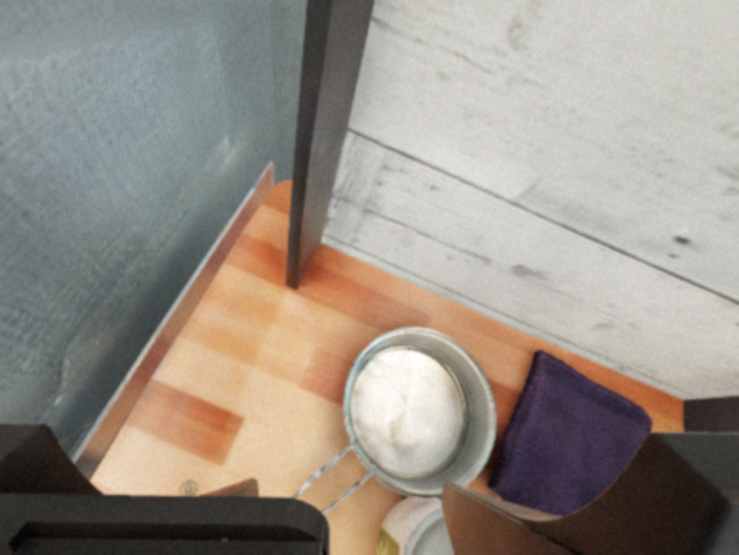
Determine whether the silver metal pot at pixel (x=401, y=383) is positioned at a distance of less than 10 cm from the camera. no
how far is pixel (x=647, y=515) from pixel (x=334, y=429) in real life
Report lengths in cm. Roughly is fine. 20 cm
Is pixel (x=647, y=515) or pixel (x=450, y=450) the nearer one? pixel (x=647, y=515)
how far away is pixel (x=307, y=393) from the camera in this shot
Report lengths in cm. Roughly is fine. 24 cm
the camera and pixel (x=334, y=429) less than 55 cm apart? yes
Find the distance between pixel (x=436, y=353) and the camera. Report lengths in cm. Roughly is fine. 26 cm
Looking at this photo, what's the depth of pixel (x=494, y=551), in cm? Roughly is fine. 10 cm
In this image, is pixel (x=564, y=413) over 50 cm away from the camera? no
